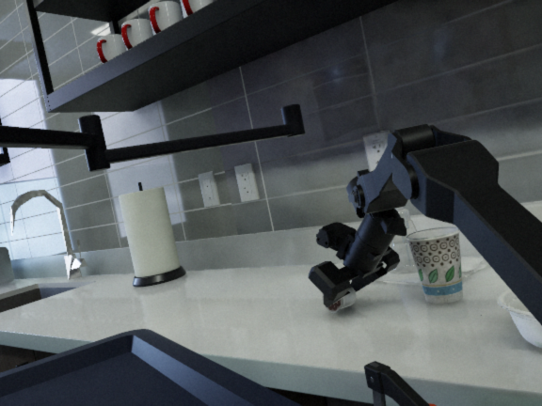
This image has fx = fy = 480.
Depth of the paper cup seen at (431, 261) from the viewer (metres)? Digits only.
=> 0.78
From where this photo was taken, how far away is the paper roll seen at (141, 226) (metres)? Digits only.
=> 1.52
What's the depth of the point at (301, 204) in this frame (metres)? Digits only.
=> 1.35
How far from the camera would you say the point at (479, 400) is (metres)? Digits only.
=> 0.51
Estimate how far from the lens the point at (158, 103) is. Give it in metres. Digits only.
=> 1.66
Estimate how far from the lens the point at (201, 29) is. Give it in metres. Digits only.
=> 1.04
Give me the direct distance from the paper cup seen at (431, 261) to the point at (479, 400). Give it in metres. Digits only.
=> 0.30
